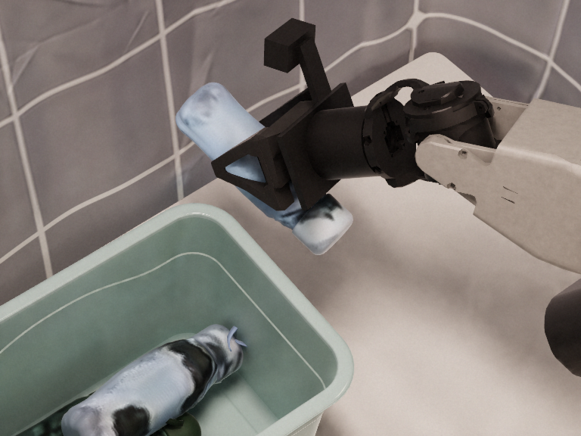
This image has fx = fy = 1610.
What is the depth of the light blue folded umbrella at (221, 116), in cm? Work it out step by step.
Physical span: about 5.0 cm
Edge pixels: (195, 143), (237, 101)
Span in pixels = sqrt((237 - 195)^2 + (143 - 101)^2) = 59 px
Depth = focal length * physical span / span in pixels = 1610 * 5.0 / 59 = 136.4 cm
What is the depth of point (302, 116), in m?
1.29
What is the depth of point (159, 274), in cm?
136.4
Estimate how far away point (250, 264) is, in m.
1.31
